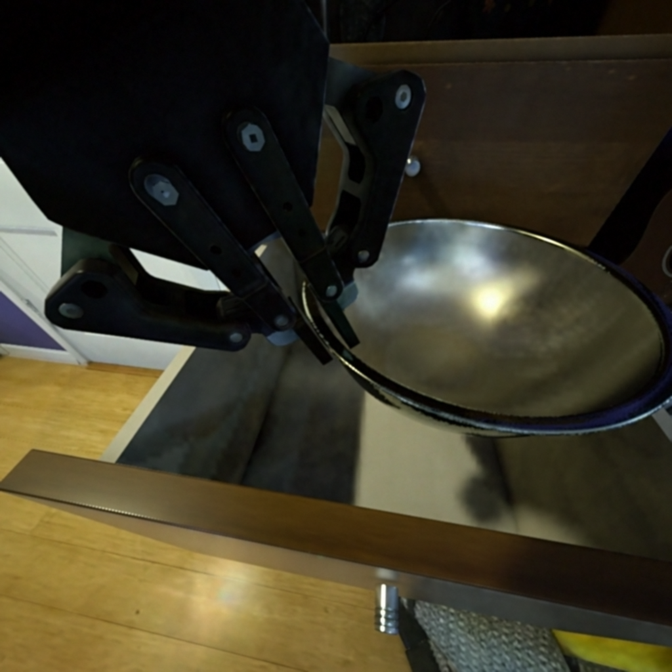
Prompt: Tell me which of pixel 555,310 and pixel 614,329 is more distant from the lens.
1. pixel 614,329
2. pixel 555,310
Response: 2. pixel 555,310

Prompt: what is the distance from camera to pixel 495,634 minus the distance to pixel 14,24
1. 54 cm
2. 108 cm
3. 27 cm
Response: 1. 54 cm

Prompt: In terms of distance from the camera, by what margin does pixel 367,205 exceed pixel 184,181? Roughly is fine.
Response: 3 cm

